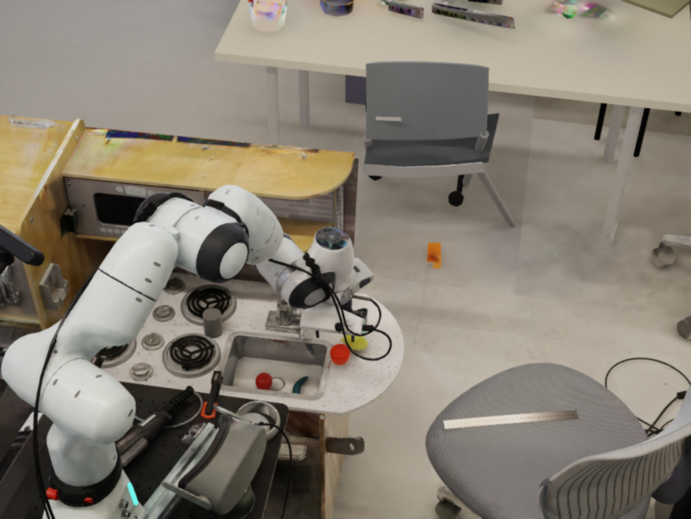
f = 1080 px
What's the spatial distance between the headset near [218, 484] and the chair near [568, 461]?
[A] 0.88 m
[B] 0.45 m
[C] 1.70 m
Answer: A
Report the depth value at the headset near [218, 484].
[A] 1.94 m
[B] 4.23 m
Answer: A
What distance is the metal ruler near [521, 419] from the camera at?
[A] 4.77 m
[B] 9.06 m
[C] 1.32 m
[D] 2.51 m
Answer: D
Depth reading at the spot at pixel [554, 219]?
[A] 3.77 m
[B] 6.16 m
[C] 16.47 m
[D] 10.08 m
Answer: A
Let me know the depth of the chair near [568, 461].
[A] 2.42 m
[B] 1.28 m
Answer: A
Along the optical axis, what's the offset from the spot at pixel [127, 454] to the spot at pixel [241, 274]?
[A] 1.01 m
[B] 1.67 m
[C] 0.61 m
Answer: C
